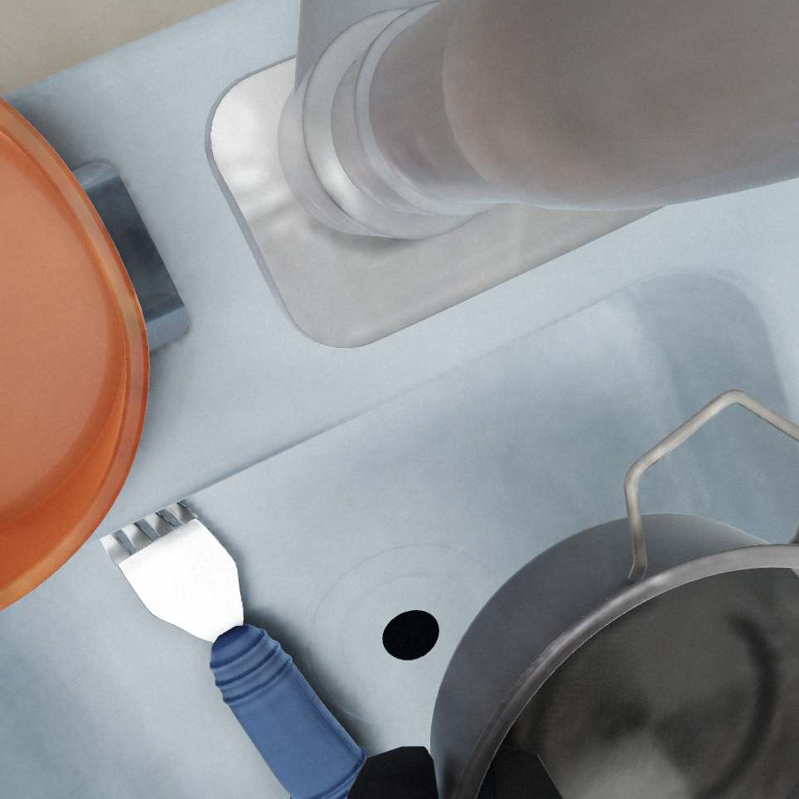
The blue handled fork at pixel x=244, y=664: how far in front of the fingers, along the direction the hand points?
Answer:
Looking down the gripper's axis, the fingertips are behind the blue handled fork at pixel x=244, y=664 by 7.1 cm.
You're trying to reach the blue handled fork at pixel x=244, y=664. Move left or right?
Answer:
The lateral correction needed for the blue handled fork at pixel x=244, y=664 is to the left.
